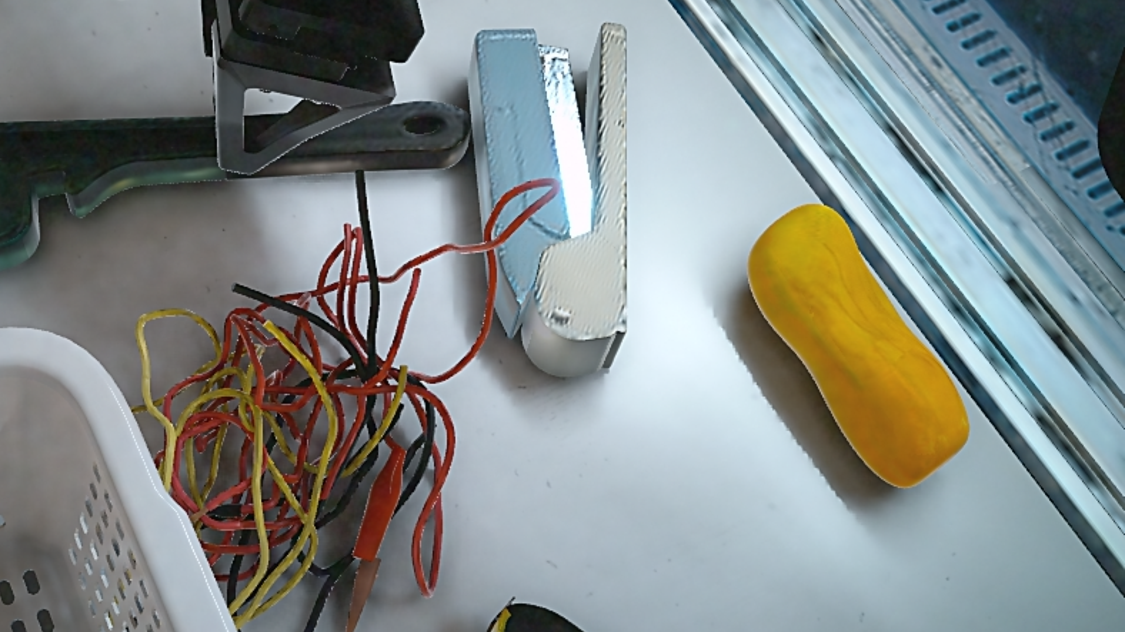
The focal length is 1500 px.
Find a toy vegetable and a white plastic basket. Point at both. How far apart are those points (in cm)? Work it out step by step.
Toy vegetable: pixel (924, 407), depth ~ 55.0 cm
White plastic basket: pixel (56, 448), depth ~ 50.2 cm
Offset across the image ~ 30.8 cm
Depth offset = 55.0 - 50.2 = 4.8 cm
Distance = sqrt(offset across the image**2 + depth offset**2) = sqrt(30.8**2 + 4.8**2) = 31.2 cm
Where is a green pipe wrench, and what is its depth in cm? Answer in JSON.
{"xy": [17, 160], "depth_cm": 60.6}
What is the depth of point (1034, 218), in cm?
64.1
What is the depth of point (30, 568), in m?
0.542
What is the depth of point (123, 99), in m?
0.647
